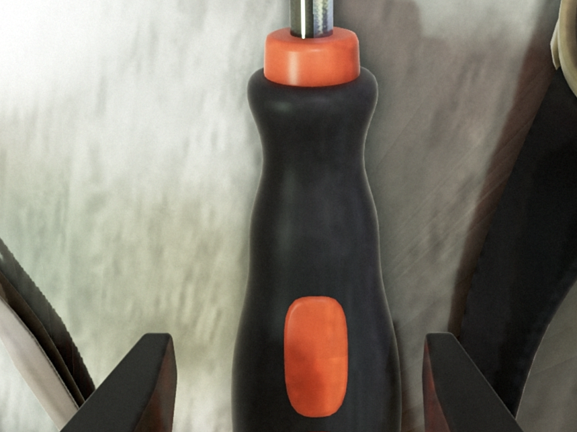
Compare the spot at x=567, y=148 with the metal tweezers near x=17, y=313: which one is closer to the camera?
the spot at x=567, y=148
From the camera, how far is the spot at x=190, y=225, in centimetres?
approx. 17.0 centimetres
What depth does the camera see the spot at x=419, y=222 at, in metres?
approx. 0.167 metres
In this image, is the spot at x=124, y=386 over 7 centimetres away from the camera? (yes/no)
yes
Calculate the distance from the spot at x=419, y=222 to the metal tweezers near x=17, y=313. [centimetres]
approx. 7.8 centimetres
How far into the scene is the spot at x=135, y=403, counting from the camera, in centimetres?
approx. 12.6 centimetres
